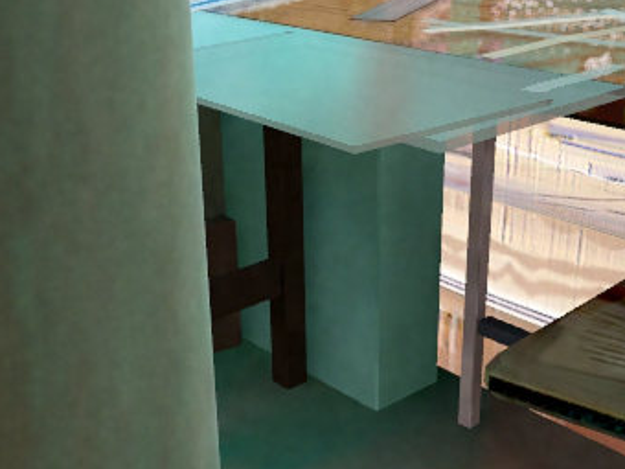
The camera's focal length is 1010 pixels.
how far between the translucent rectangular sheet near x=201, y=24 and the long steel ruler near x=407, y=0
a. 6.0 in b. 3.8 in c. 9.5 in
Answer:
a
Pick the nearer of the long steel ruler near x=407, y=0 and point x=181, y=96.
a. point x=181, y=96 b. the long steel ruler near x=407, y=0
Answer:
a
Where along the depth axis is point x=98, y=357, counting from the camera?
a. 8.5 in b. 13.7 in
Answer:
b
